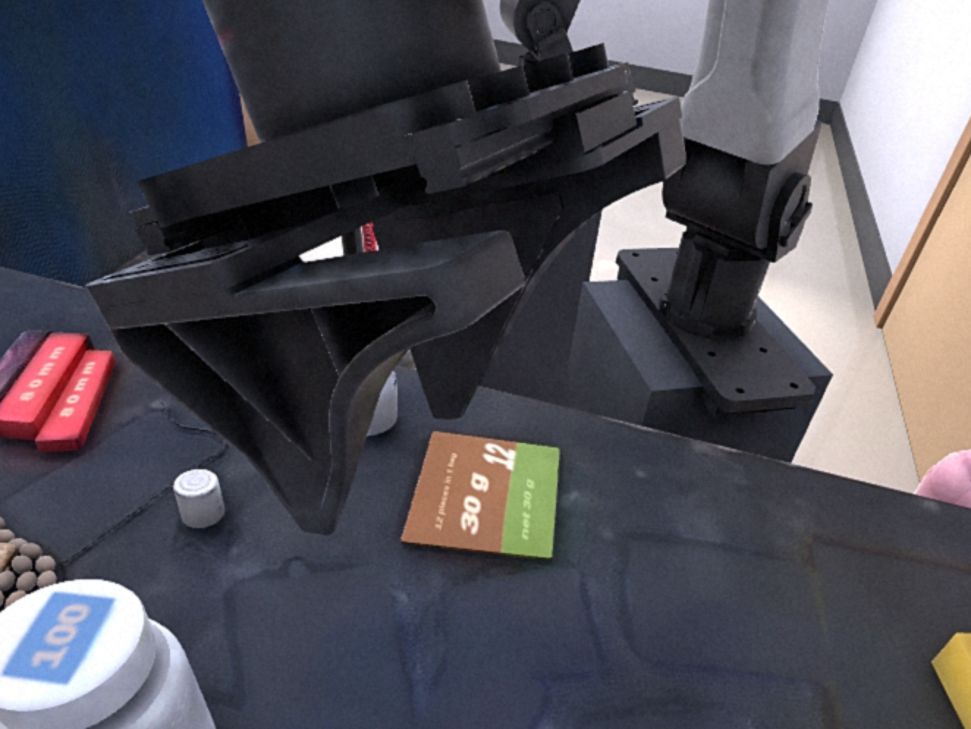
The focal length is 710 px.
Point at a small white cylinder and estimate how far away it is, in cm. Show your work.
Position in the image: (198, 492)
Endpoints: (192, 470), (206, 526)
Apparent size = √((206 − 192)² + (526 − 470)²) = 58 px
Actual size ≈ 2.7 cm
Distance = focal length × actual size ÷ apparent size = 710 × 2.7 ÷ 58 = 33.1 cm
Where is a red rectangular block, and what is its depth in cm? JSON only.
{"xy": [13, 418], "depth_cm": 35.6}
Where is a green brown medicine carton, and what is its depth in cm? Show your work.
Position in the image: (483, 492)
Endpoints: (416, 487), (555, 503)
Apparent size = √((555 − 416)² + (503 − 487)²) = 140 px
Actual size ≈ 7.2 cm
Distance = focal length × actual size ÷ apparent size = 710 × 7.2 ÷ 140 = 36.5 cm
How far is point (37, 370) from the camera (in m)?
0.386
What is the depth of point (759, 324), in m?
0.515
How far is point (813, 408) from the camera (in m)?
0.516
